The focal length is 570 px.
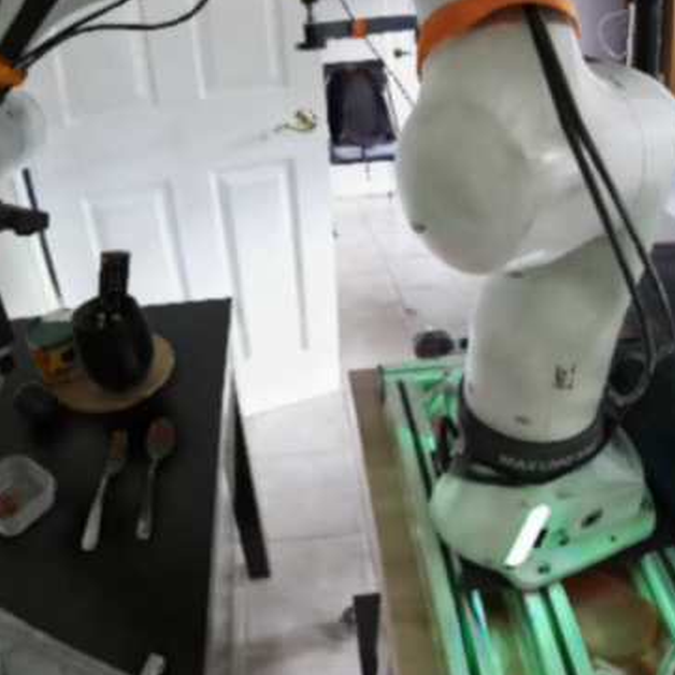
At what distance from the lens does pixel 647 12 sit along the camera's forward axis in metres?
0.458

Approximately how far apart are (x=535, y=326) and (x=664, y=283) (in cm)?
41.0

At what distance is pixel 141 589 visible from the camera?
18.45 inches

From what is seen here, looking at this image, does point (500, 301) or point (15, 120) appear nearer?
point (500, 301)

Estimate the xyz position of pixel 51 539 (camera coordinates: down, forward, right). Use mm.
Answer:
(215, 510, -292)

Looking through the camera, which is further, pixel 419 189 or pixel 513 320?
pixel 513 320

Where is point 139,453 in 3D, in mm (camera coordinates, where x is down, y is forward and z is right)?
(137, 621, -228)

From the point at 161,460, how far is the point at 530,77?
0.541 metres

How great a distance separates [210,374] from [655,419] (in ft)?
1.811

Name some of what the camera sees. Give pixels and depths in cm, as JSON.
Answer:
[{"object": "plastic container", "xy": [38, 477], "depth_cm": 56.3}, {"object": "black container", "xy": [109, 369], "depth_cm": 65.1}]

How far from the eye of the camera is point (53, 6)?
33.3 cm

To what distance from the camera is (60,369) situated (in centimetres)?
69.9

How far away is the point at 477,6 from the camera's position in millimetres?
252

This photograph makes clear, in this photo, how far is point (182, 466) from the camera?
605 millimetres

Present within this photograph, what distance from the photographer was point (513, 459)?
39.4 centimetres

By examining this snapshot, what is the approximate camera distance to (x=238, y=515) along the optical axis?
1.136m

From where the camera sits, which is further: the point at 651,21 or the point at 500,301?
the point at 651,21

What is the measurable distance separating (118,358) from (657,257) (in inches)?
28.48
